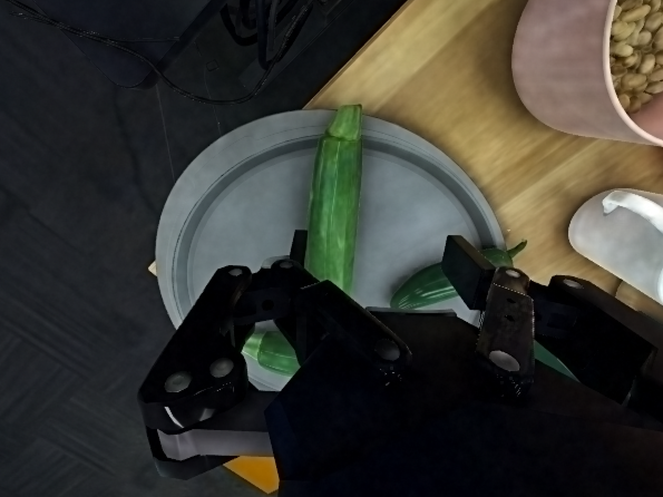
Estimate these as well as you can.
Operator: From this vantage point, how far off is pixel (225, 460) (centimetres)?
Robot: Approximately 7.5 cm.
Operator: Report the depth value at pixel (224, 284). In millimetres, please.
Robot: 99 mm, roughly.
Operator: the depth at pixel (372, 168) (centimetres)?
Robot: It's about 23.9 cm away.
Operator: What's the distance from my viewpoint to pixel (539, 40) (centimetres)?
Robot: Roughly 16.7 cm from the viewpoint.
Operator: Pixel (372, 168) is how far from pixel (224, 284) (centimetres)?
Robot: I'd say 17.6 cm.
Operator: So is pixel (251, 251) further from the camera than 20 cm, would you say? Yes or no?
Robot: yes
